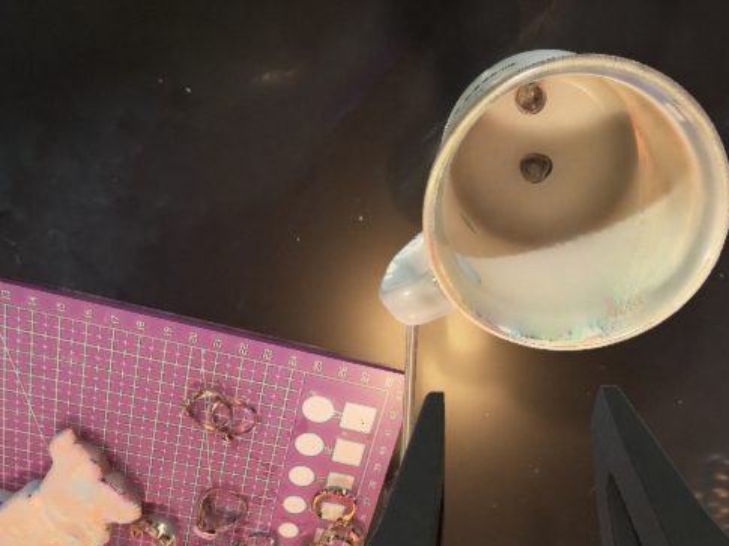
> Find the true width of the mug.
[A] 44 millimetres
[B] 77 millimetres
B
